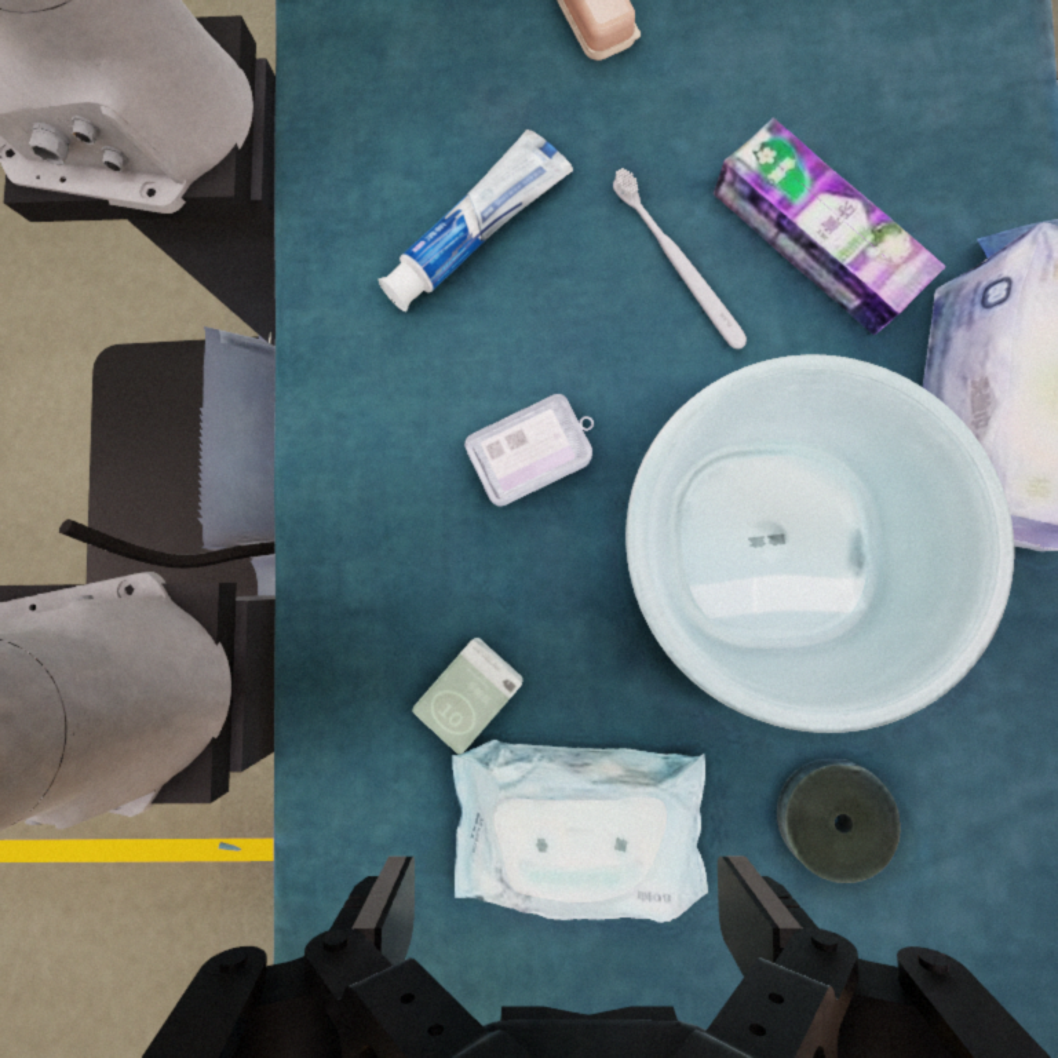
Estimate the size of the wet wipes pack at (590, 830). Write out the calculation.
Actual span ≈ 18.1 cm
Opposite edges: (457, 828), (699, 832)
Span in pixels = √((699 − 457)² + (832 − 828)²) = 242 px
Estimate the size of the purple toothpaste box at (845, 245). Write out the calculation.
Actual span ≈ 18.4 cm
Opposite edges: (737, 150), (910, 301)
Span in pixels = √((910 − 737)² + (301 − 150)²) = 230 px
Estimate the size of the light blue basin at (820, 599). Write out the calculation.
Actual span ≈ 25.8 cm
Opposite edges: (682, 406), (957, 681)
Span in pixels = √((957 − 682)² + (681 − 406)²) = 389 px
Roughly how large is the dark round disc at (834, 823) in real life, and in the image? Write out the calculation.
Actual span ≈ 8.6 cm
Opposite edges: (799, 859), (878, 779)
Span in pixels = √((878 − 799)² + (859 − 779)²) = 112 px
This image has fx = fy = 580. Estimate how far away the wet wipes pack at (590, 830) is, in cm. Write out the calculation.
Distance from the camera = focal length × actual span / span in pixels = 580 × 18.1 / 242 = 43.4 cm
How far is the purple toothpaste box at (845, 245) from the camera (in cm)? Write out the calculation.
Distance from the camera = focal length × actual span / span in pixels = 580 × 18.4 / 230 = 46.4 cm
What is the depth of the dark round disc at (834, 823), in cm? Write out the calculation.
Distance from the camera = focal length × actual span / span in pixels = 580 × 8.6 / 112 = 44.5 cm
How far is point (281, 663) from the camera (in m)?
0.480
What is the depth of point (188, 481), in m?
1.068
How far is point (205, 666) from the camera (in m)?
0.441
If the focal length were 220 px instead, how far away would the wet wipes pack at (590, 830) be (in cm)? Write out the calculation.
Distance from the camera = focal length × actual span / span in pixels = 220 × 18.1 / 242 = 16.5 cm
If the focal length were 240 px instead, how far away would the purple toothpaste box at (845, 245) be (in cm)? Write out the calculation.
Distance from the camera = focal length × actual span / span in pixels = 240 × 18.4 / 230 = 19.2 cm
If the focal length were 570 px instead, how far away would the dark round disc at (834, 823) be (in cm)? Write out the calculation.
Distance from the camera = focal length × actual span / span in pixels = 570 × 8.6 / 112 = 43.8 cm
